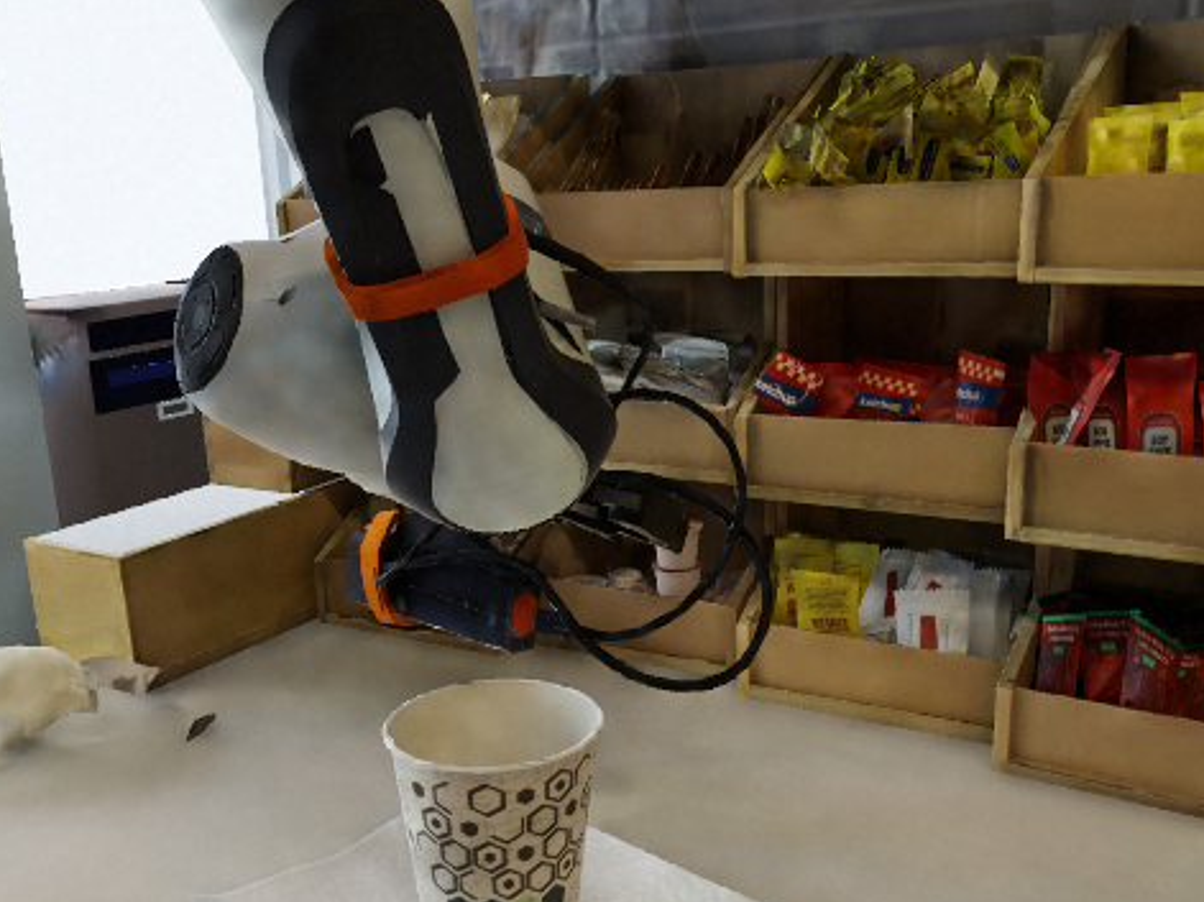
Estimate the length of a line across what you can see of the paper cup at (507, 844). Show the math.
Physical size ≈ 7.0 cm
Endpoints: (409, 844), (584, 844)
Size in pixels = 584 − 409 = 175 px
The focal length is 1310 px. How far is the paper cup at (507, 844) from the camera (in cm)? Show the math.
Distance from the camera = focal length × physical size / size in pixels = 1310 × 7.0 / 175 = 52.4 cm
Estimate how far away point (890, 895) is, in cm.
60.2
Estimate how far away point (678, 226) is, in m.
0.788
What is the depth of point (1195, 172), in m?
0.584
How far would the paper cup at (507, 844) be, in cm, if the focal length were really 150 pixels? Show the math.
Distance from the camera = focal length × physical size / size in pixels = 150 × 7.0 / 175 = 6.0 cm
